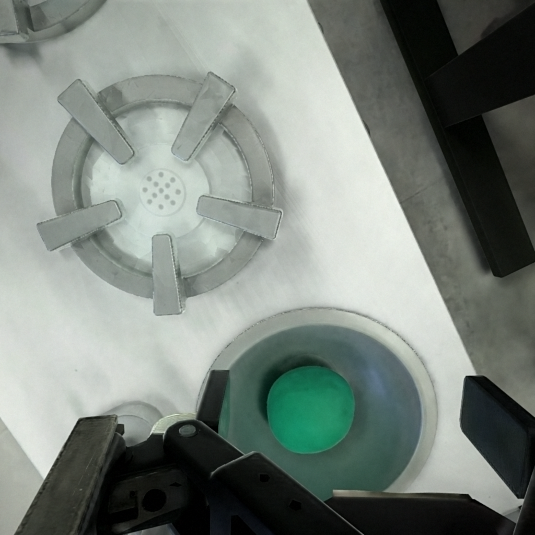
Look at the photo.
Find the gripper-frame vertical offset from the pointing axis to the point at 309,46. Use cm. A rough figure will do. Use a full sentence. In the end effector's frame, the vertical correction needed to align with the point at 309,46 is 16 centimeters up.
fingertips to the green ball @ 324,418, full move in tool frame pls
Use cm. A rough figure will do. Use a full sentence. Measured from the fingertips in the tool frame, the green ball @ 324,418 lies 1 centimeter to the right, 8 centimeters down and 11 centimeters forward.
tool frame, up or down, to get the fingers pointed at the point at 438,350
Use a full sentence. For pointing at the point at 438,350, the required vertical shift in the end effector's frame is down.
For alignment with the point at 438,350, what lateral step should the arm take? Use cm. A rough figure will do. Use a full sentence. The left-right offset of the point at 438,350 with respect to the end effector is 8 centimeters to the right.
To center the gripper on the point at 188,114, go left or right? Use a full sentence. Compared with the jaws, the point at 188,114 is off to the left.
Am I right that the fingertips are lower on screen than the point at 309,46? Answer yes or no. Yes.
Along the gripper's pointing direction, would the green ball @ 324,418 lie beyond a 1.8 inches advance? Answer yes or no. Yes.
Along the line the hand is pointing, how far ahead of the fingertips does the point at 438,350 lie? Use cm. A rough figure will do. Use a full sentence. The fingertips would draw level with the point at 438,350 after a forward move of 11 centimeters.
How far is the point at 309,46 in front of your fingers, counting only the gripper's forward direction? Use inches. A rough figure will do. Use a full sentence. Measured along the approach axis, the fingertips are short of the point at 309,46 by 4 inches.
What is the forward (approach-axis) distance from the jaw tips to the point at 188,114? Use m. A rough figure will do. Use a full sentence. Ignoring sideways offset, the point at 188,114 is ahead of the fingertips along the tool axis by 0.08 meters.
